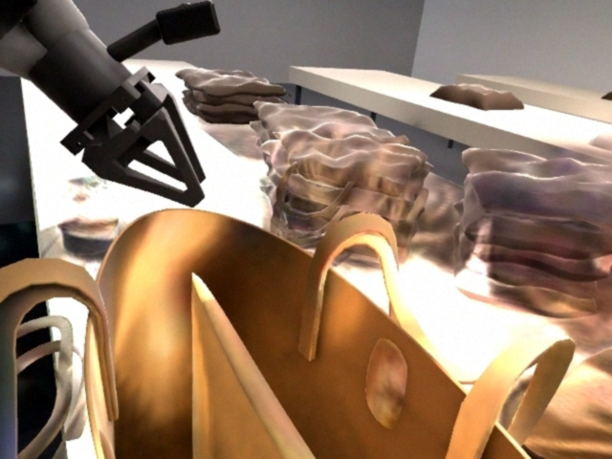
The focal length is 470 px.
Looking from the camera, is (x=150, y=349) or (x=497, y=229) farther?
(x=497, y=229)

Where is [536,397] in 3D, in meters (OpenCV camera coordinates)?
(0.133, 0.096, 0.271)

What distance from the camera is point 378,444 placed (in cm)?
31.7

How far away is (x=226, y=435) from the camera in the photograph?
0.323 metres

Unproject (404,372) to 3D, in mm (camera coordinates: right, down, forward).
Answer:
(58, 84, 279)

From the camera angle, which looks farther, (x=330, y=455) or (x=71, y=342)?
(x=71, y=342)

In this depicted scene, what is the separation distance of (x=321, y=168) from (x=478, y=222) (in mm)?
340

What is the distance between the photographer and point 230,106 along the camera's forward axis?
1.956 metres

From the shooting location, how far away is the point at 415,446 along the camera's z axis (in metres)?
0.279

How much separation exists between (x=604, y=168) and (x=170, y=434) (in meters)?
0.973

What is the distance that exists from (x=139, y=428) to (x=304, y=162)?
26.28 inches

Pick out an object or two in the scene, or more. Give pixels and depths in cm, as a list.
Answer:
- small dark container (86, 242): 88.7 cm
- bag (66, 339): 62.9 cm

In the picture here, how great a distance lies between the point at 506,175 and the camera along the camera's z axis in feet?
2.768

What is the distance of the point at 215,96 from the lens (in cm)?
191.1

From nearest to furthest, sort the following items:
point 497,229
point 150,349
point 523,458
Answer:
point 523,458 → point 150,349 → point 497,229

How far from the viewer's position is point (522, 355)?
221 mm

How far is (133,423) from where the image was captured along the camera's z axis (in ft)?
1.442

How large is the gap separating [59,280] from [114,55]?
183 mm
